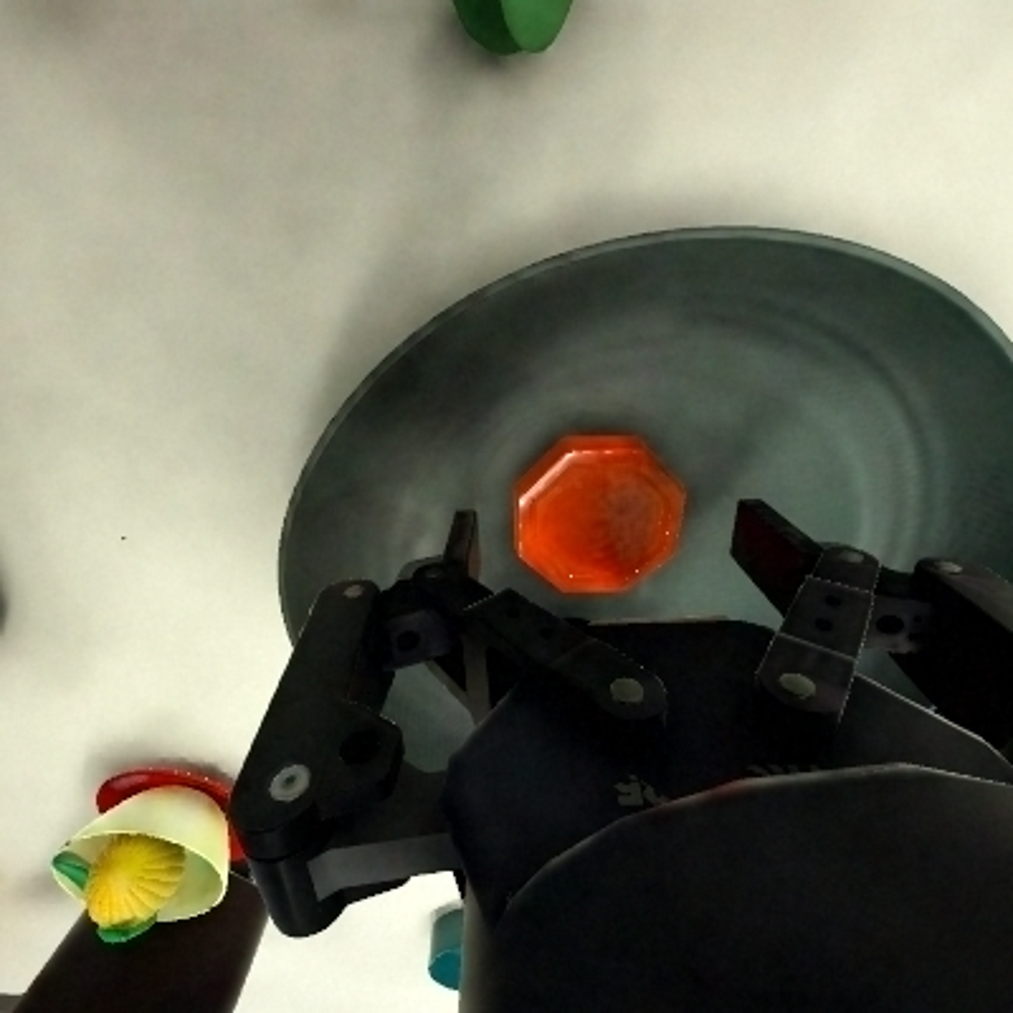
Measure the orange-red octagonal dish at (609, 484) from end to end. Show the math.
Real size: about 5.8 cm
Edge pixels: (514, 514), (680, 514)
Apparent size = 680 - 514 = 166 px
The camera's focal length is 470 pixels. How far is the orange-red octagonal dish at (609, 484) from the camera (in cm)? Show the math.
Depth = focal length * real size / apparent size = 470 * 5.8 / 166 = 16.4 cm
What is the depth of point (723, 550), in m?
0.187
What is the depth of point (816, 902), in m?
0.031
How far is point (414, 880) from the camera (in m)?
0.348
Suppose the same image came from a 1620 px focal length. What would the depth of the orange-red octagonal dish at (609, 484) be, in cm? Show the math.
Depth = focal length * real size / apparent size = 1620 * 5.8 / 166 = 56.6 cm
